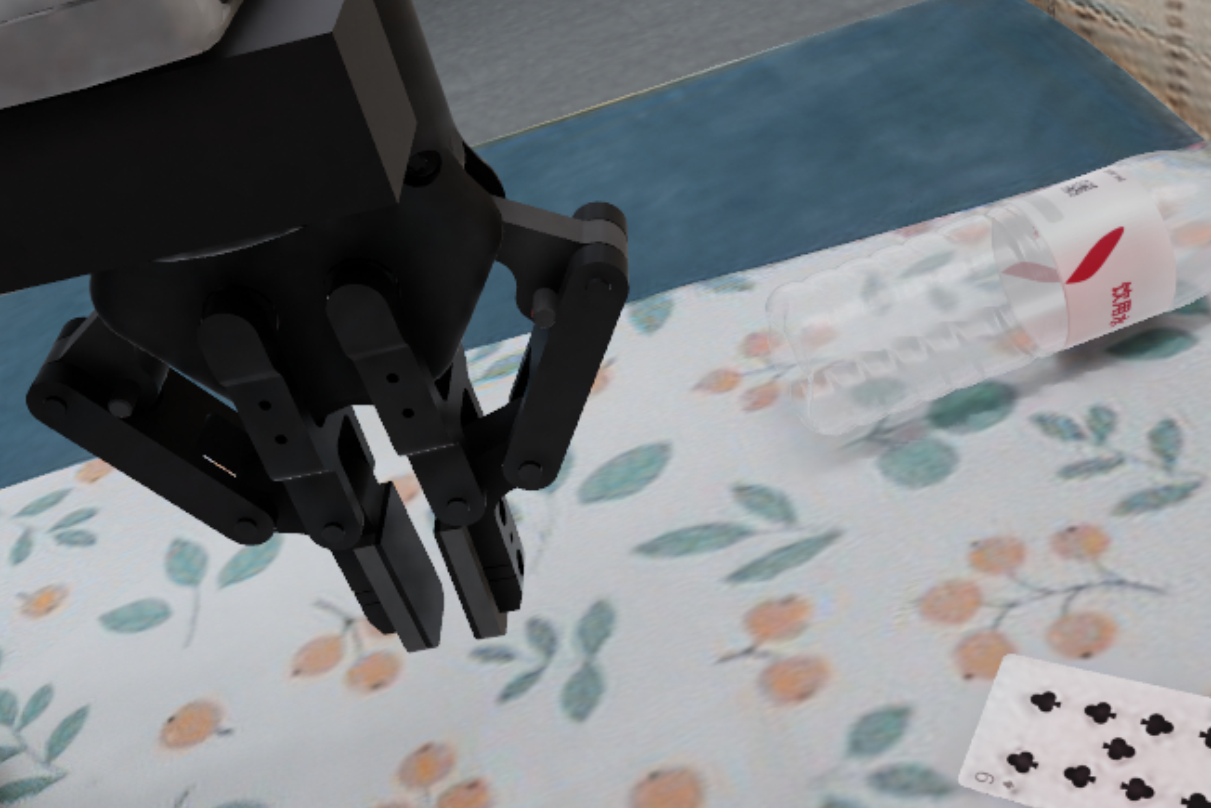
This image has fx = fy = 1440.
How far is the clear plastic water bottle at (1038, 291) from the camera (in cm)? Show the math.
True span: about 6.2 cm
Endpoints: (1006, 204), (1060, 351)
Span in pixels = sqrt((1060 - 1006)^2 + (351 - 204)^2) = 157 px
Distance = focal length * true span / span in pixels = 1440 * 6.2 / 157 = 56.9 cm
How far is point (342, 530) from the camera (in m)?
0.32
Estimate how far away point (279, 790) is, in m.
0.51
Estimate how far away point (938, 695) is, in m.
0.47
